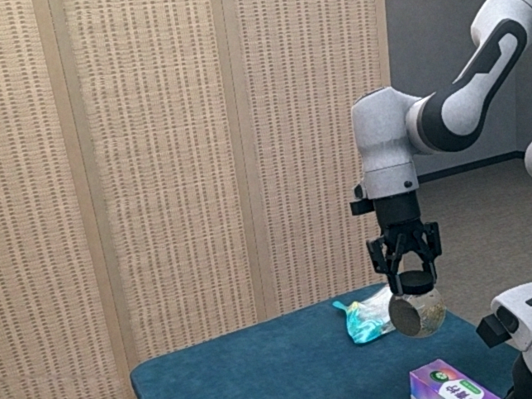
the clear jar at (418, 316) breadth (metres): 0.095
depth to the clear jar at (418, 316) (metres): 0.949
